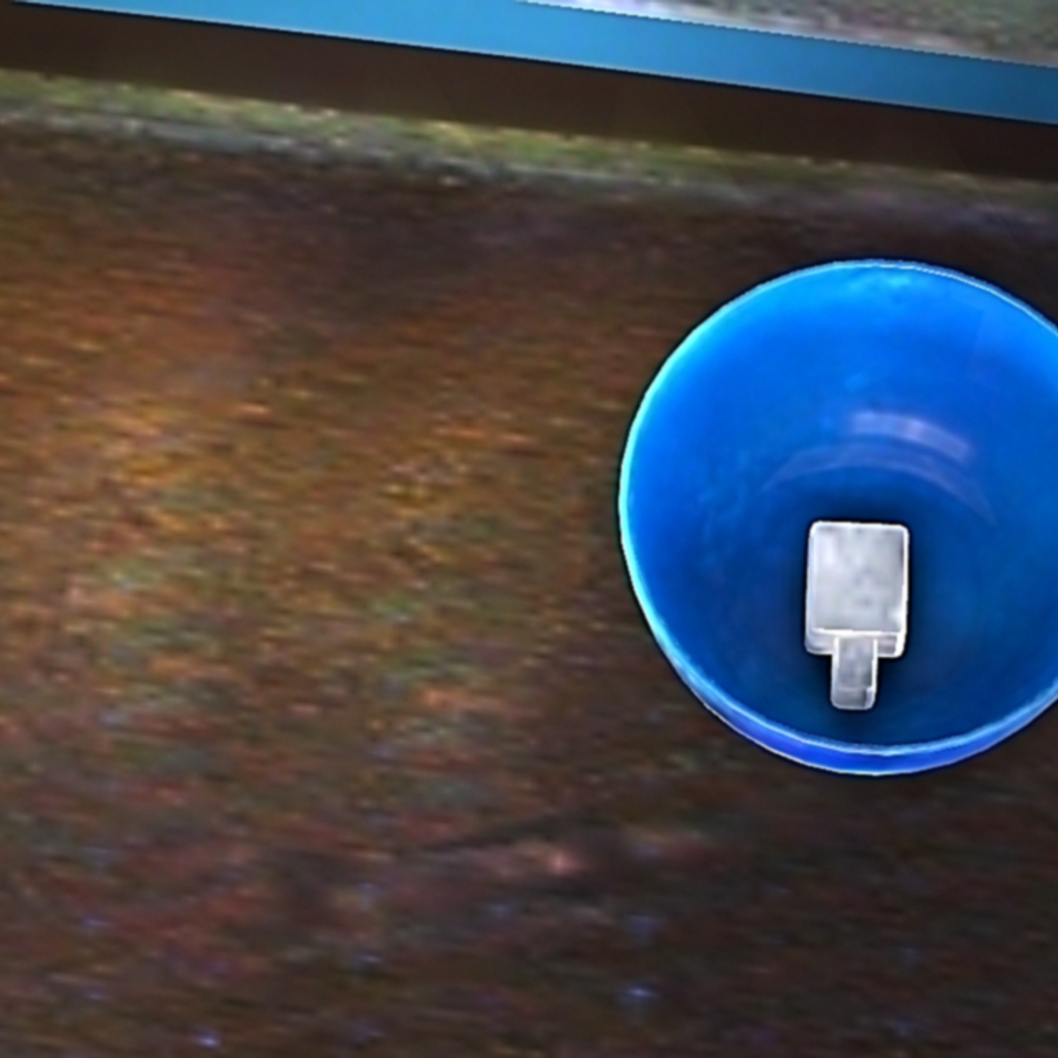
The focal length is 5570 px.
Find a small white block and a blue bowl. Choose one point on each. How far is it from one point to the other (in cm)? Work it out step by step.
Small white block: pixel (850, 579), depth ≈ 96.9 cm
Blue bowl: pixel (937, 405), depth ≈ 98.0 cm
Gap in the image plane ≈ 3.4 cm
Depth gap = 98.0 − 96.9 = 1.1 cm
Distance = √(gap in the image plane² + depth gap²) = √(3.4² + 1.1²) = 3.6 cm
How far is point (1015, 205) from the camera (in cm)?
100.7
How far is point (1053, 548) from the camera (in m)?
0.973
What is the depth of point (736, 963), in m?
0.962
